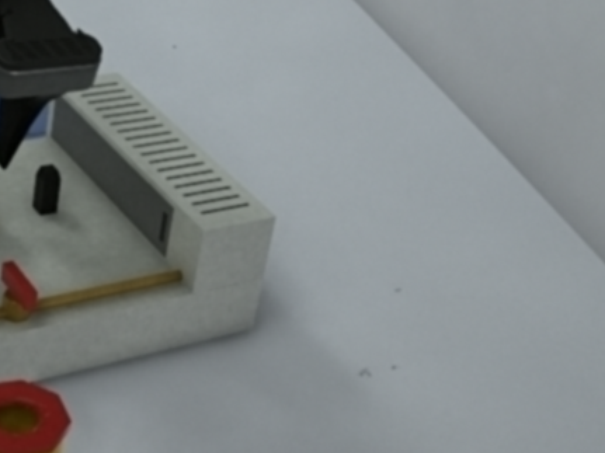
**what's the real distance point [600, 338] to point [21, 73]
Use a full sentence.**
Measured in 3D, the distance from point [600, 338] to point [21, 73] is 51.2 cm.

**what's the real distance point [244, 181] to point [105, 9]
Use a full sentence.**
Measured in 3D, the distance from point [244, 181] to point [105, 9] is 36.4 cm.

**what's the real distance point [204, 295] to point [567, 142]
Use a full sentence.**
Measured in 3D, the distance from point [204, 295] to point [567, 142] is 43.0 cm.

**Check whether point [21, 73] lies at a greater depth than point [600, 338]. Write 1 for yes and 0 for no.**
0

